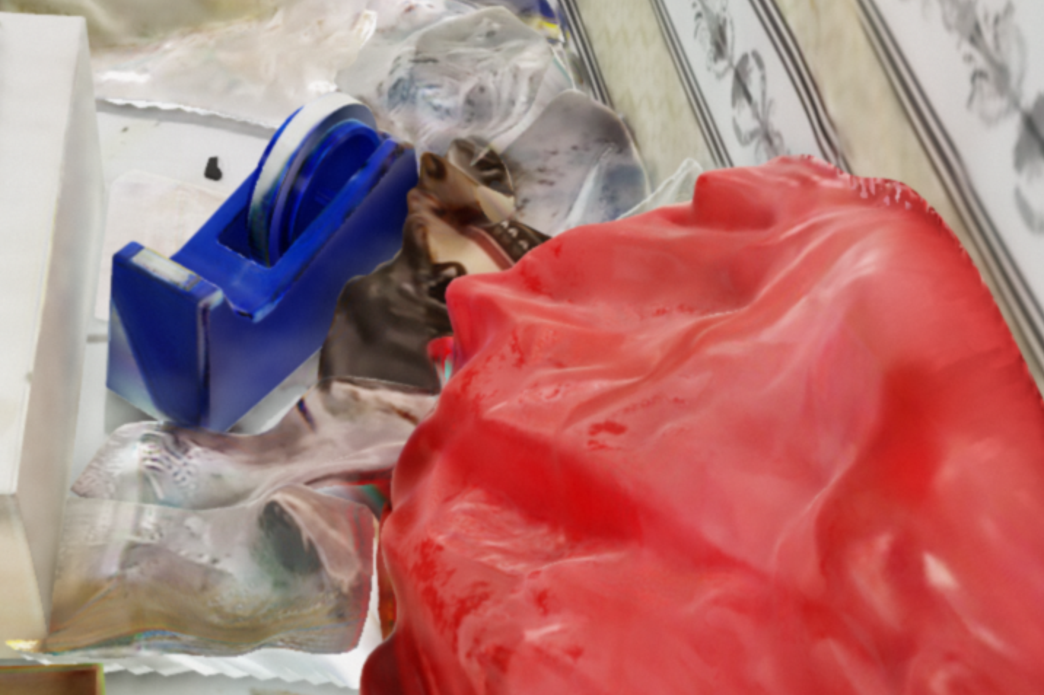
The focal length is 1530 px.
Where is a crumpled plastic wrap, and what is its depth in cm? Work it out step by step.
Location: (311, 571)
Endpoints: (56, 568), (377, 589)
Apparent size = sqrt((377 - 56)^2 + (589 - 568)^2) = 322 px
Physical size: about 13.1 cm
Distance = focal length * physical size / apparent size = 1530 * 13.1 / 322 = 62.2 cm
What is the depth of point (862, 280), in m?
0.48
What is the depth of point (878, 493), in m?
0.44
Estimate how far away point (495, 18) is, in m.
0.88
